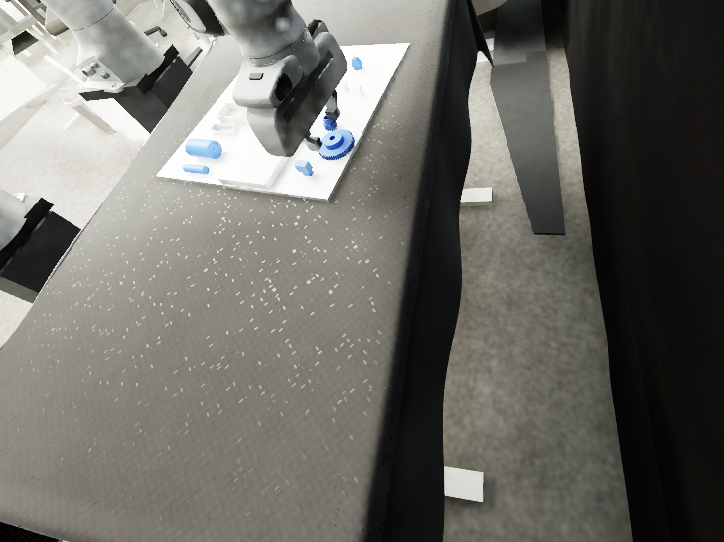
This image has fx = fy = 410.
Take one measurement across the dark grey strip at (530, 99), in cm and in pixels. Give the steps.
Physical size ≈ 23.3 cm
Endpoints: (494, 103), (551, 97)
Size in the image = √((551 − 494)² + (103 − 97)²) = 57 px
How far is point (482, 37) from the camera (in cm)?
117.1
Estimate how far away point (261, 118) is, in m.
0.515
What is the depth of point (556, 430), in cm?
104.2
